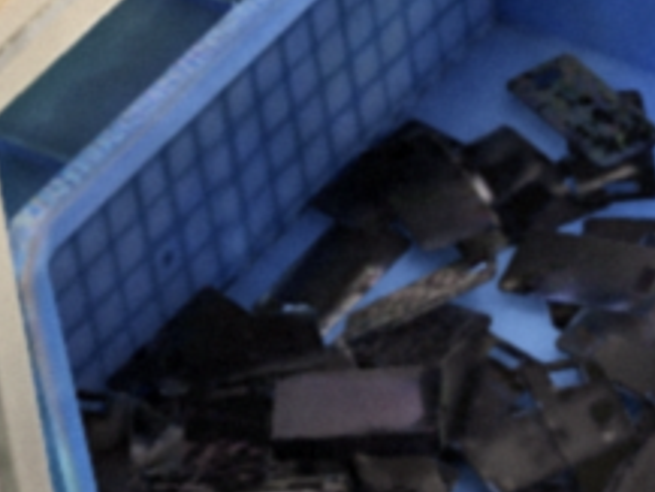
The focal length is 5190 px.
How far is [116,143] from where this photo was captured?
5.547 feet

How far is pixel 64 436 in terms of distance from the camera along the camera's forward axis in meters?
1.72

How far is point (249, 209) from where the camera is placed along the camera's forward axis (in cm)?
210.2

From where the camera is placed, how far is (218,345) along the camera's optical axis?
2.06 metres

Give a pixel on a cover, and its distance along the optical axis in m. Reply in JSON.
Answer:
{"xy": [342, 282], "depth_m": 2.099}

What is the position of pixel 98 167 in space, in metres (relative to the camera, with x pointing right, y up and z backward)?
(-0.074, 0.025, -1.684)

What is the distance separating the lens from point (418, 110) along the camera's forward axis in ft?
7.13

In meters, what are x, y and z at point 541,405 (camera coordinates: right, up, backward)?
(0.083, -0.062, -2.020)

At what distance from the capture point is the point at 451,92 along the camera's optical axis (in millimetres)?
2179

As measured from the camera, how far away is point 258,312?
2.09 meters

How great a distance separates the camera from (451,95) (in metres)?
2.18
